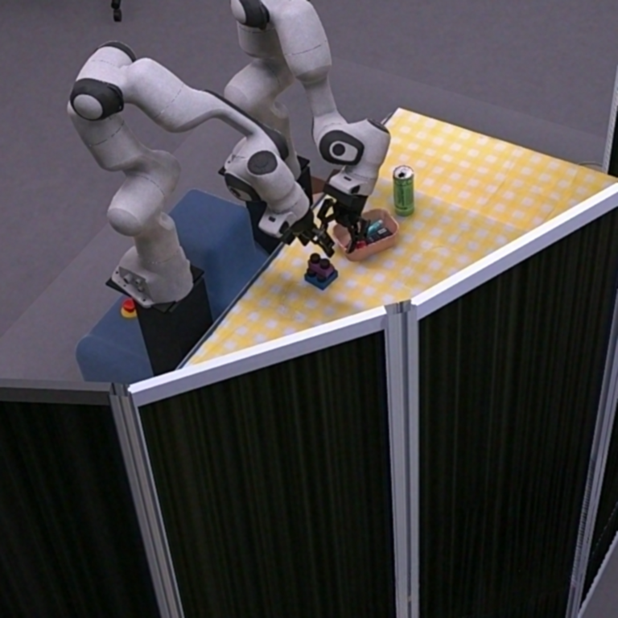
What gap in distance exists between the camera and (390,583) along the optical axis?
249.6cm

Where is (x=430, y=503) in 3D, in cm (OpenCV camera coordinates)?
(22.9, 36.7, 233.0)

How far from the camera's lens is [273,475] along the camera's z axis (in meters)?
2.089

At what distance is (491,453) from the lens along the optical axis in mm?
2344

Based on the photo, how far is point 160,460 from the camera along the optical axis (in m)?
1.957

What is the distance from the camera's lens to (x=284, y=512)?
7.178ft

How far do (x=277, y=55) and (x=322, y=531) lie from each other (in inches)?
55.02

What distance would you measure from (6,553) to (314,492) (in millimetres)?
576

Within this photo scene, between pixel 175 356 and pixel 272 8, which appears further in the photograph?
pixel 175 356

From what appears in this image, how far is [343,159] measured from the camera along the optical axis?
3050mm

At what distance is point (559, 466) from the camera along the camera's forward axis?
256.6cm

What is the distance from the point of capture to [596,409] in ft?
8.186

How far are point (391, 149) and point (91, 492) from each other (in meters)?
1.794

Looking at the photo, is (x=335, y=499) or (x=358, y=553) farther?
(x=358, y=553)

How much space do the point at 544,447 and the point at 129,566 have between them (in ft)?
2.794

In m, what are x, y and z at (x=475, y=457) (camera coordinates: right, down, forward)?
(0.312, 0.279, 2.319)

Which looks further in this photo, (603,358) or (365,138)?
(365,138)
